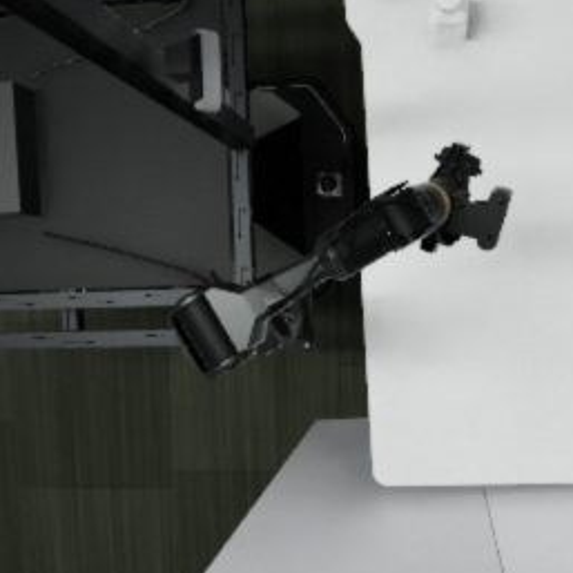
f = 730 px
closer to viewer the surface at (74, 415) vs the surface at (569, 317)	The surface at (569, 317)
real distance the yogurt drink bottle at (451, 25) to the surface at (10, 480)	6.0ft
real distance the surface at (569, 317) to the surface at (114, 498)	4.9ft
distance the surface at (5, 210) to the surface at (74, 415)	3.3ft
